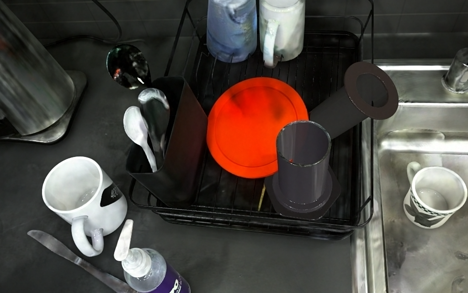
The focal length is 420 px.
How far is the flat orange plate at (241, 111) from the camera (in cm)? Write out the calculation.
Physical size ≈ 15.6 cm
Edges: (226, 170), (280, 80)
Size in pixels = √((280 - 226)² + (170 - 80)²) = 105 px
Depth = focal length · physical size / size in pixels = 420 · 15.6 / 105 = 62.4 cm
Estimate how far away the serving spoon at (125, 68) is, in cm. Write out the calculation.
Physical size ≈ 5.2 cm
Edges: (109, 73), (147, 62)
Size in pixels = √((147 - 109)² + (73 - 62)²) = 40 px
Depth = focal length · physical size / size in pixels = 420 · 5.2 / 40 = 54.6 cm
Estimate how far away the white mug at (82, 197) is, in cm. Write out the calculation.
Physical size ≈ 13.0 cm
Edges: (58, 163), (109, 233)
Size in pixels = √((109 - 58)² + (233 - 163)²) = 87 px
Depth = focal length · physical size / size in pixels = 420 · 13.0 / 87 = 62.8 cm
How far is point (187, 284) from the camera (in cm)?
57.6
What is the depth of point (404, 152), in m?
0.79
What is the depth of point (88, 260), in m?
0.64
